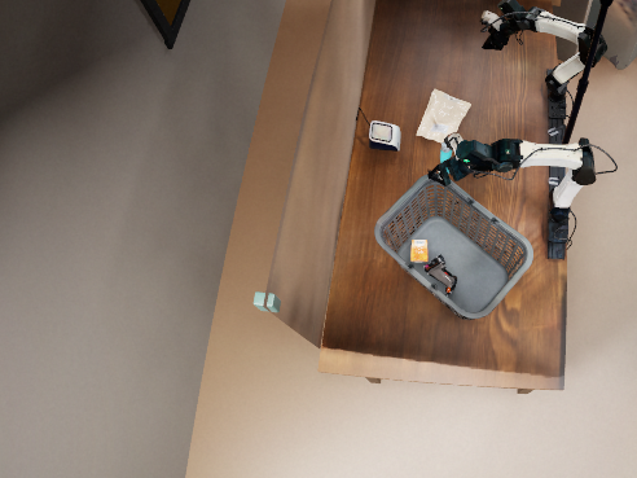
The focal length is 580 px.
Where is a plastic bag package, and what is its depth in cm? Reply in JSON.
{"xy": [433, 125], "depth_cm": 218.4}
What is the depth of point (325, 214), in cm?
179.4
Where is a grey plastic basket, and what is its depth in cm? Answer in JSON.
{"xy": [474, 297], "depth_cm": 186.5}
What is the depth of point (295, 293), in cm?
145.8
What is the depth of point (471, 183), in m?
2.071
